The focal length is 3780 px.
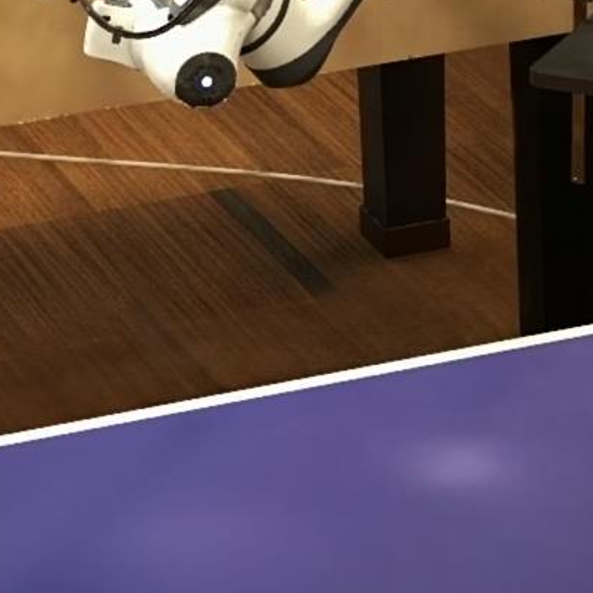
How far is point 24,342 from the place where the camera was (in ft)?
18.118

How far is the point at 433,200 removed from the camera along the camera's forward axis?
5.740 m

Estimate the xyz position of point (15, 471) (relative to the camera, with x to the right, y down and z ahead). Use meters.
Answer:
(-0.255, 0.159, 3.428)

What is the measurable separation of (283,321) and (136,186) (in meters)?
0.591

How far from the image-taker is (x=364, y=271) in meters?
5.714

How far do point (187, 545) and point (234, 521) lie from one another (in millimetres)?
58

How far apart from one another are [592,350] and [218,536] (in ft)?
1.649

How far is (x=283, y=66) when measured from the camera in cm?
423.6

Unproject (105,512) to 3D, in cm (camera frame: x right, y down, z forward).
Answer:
(-16.9, 19.2, 334.9)

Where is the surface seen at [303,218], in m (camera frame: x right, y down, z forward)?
(0.012, -0.122, 5.910)

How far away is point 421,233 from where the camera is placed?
5750mm

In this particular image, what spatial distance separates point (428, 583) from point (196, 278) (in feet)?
8.278

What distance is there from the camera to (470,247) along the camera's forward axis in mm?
5782

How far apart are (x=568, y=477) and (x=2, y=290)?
2414 millimetres

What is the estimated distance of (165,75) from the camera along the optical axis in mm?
4179

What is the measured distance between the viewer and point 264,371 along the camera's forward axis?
5403mm

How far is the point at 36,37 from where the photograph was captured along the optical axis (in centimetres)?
473.7
